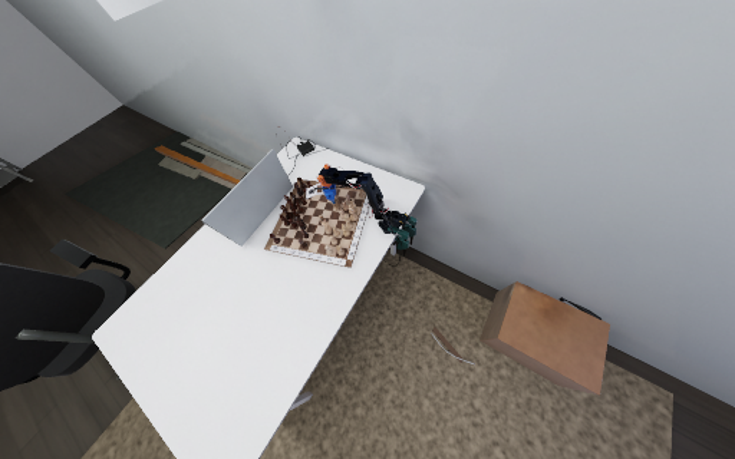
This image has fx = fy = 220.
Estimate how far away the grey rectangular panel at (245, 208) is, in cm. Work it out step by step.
Real span ≈ 35.0 cm
Edges: (221, 233), (284, 170)
Span in pixels = √((284 − 221)² + (233 − 170)²) = 89 px
Depth = focal length × real span / span in pixels = 220 × 35.0 / 89 = 86.5 cm
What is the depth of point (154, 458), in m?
1.211
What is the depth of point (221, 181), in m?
2.173
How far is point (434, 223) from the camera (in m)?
1.201
